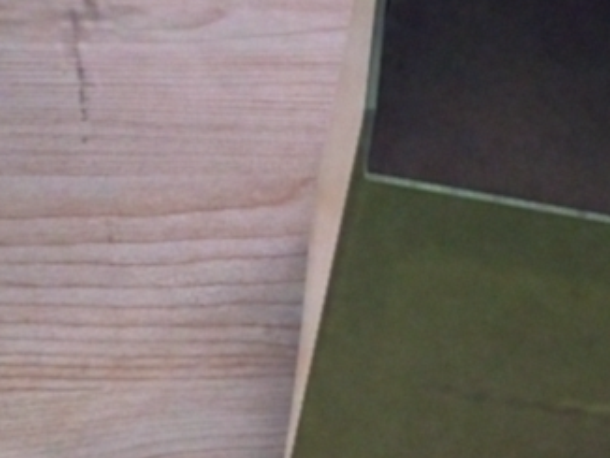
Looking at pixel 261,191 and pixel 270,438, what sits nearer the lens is pixel 270,438.
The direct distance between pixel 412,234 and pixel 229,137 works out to 20.3 cm.
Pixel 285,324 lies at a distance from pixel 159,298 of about 3.7 cm.
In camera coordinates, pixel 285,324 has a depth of 36.5 cm.
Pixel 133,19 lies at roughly 46.6 cm from the camera.
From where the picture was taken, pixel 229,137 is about 42.4 cm away.
